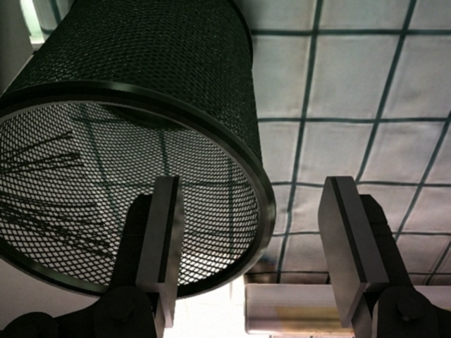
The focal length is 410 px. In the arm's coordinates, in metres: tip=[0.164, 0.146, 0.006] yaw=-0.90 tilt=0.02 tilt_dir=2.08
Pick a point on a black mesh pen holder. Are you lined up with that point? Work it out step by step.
Black mesh pen holder: at (171, 77)
Spot straight below the gripper: (247, 64)
Gap right in the picture ≈ -0.035 m
Gap up in the picture ≈ -0.009 m
Picture right, in the arm's axes = (cos(yaw), sin(yaw)) = (cos(-0.90), sin(-0.90)) = (0.622, -0.783)
Picture up, in the arm's axes = (-sin(yaw), cos(yaw)) = (0.783, 0.622)
Move = gap right * picture right + gap up * picture up = -0.035 * (0.622, -0.783) + (-0.009) * (0.783, 0.622) = (-0.029, 0.022) m
New position = tip + move = (0.164, 0.146) + (-0.029, 0.022) = (0.135, 0.168) m
Length of the move = sqrt((-0.029)^2 + 0.022^2) = 0.036 m
Lined up (within 0.02 m)? 0.036 >= 0.02, so no
